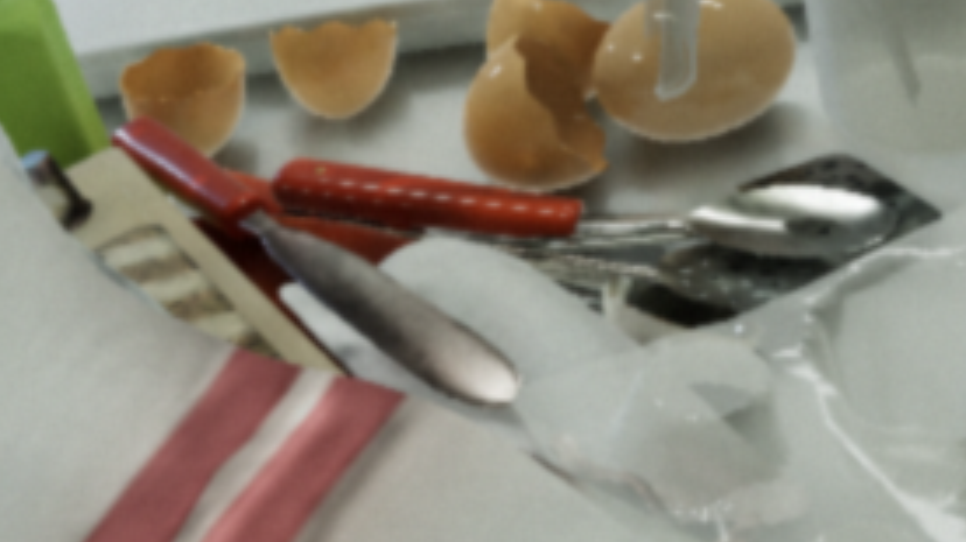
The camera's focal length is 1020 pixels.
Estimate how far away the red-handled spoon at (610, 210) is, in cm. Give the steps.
True size ≈ 16.5 cm
Endpoints: (273, 192), (895, 227)
Size in the image = √((895 - 273)² + (227 - 192)²) = 623 px
Depth = focal length × true size / size in the image = 1020 × 16.5 / 623 = 27.0 cm
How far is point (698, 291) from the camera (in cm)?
22.2
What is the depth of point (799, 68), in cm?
33.0
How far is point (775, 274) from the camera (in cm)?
23.4
